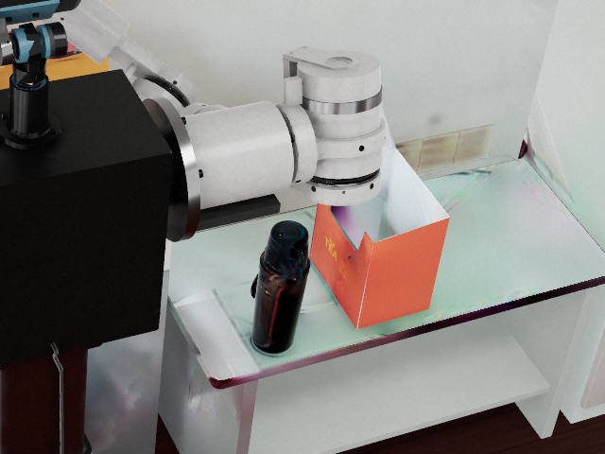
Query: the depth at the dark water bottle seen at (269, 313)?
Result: approximately 2.72 m
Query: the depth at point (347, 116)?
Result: approximately 2.01 m
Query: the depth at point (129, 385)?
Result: approximately 2.95 m
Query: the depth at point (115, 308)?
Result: approximately 1.98 m
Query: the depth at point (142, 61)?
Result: approximately 2.29 m
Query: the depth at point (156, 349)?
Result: approximately 2.91 m
